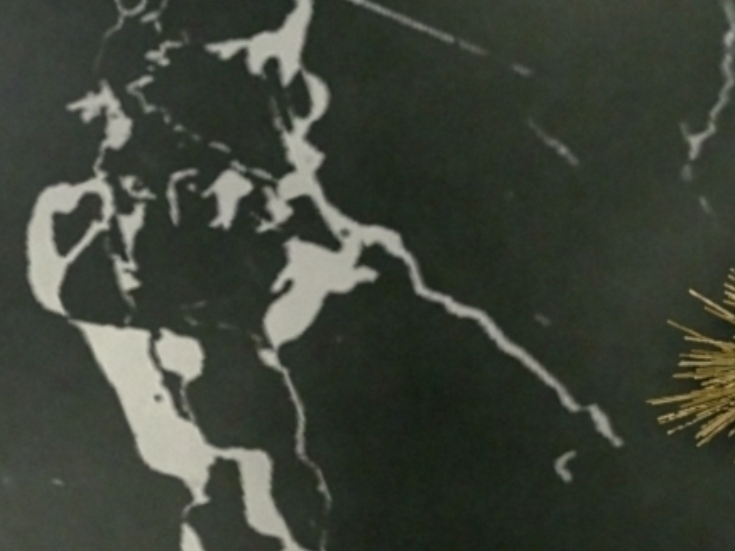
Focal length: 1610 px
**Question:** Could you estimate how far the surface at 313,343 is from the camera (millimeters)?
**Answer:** 230 mm

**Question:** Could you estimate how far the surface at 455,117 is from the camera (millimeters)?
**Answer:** 217 mm

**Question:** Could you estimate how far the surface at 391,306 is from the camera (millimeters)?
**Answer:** 225 mm

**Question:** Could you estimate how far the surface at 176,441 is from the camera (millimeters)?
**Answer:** 240 mm

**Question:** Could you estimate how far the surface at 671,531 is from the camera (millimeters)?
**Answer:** 221 mm

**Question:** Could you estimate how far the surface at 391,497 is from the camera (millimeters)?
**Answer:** 232 mm

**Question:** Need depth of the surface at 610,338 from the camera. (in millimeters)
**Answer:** 217 mm

